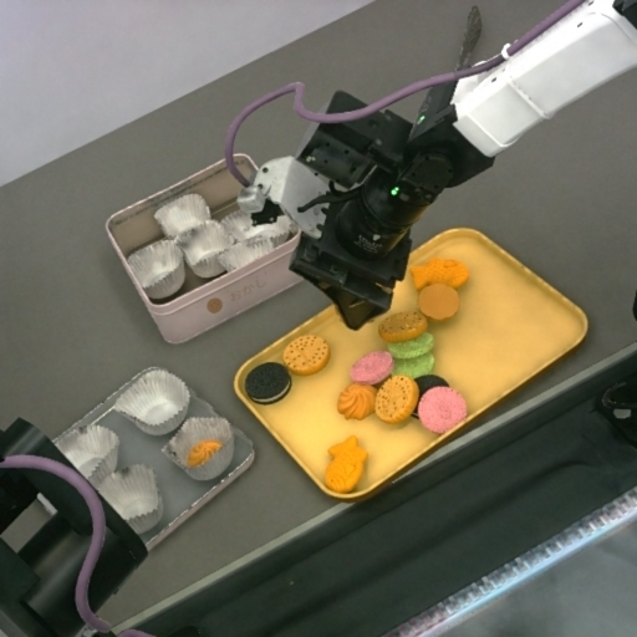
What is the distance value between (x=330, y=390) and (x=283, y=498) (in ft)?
0.422

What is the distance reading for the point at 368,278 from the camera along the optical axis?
123.3cm

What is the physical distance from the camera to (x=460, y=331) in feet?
4.473

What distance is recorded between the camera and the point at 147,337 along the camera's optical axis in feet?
4.856

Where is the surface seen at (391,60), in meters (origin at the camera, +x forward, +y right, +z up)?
(1.711, 0.090, 0.321)

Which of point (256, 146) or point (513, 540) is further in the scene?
point (256, 146)

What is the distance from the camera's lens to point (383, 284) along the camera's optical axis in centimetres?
123.6

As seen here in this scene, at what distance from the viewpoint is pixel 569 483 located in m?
1.211

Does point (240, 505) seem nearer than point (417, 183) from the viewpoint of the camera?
No

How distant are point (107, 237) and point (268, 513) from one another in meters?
0.482

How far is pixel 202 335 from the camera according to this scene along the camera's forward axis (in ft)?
4.793

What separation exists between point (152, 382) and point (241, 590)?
0.259m

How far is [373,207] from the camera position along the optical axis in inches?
46.38

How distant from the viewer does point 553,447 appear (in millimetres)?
1242

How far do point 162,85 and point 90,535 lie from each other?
101.7cm

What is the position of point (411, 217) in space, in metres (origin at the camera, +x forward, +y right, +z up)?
(1.177, 0.079, 0.087)

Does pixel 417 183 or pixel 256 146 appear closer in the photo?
pixel 417 183
